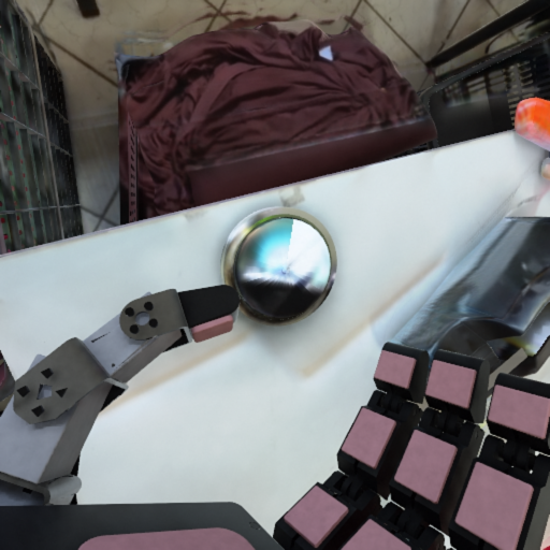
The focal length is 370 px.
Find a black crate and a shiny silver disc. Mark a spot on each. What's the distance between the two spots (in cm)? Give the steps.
Black crate: pixel (61, 184), depth: about 77.0 cm
Shiny silver disc: pixel (290, 286), depth: about 27.1 cm
Offset in the image plane: about 50.2 cm
Depth offset = 77.0 - 27.1 = 49.9 cm
Straight-line distance = sqrt(offset in the image plane^2 + depth offset^2) = sqrt(50.2^2 + 49.9^2) = 70.8 cm
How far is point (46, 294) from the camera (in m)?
0.235
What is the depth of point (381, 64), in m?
0.704
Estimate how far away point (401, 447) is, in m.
0.214
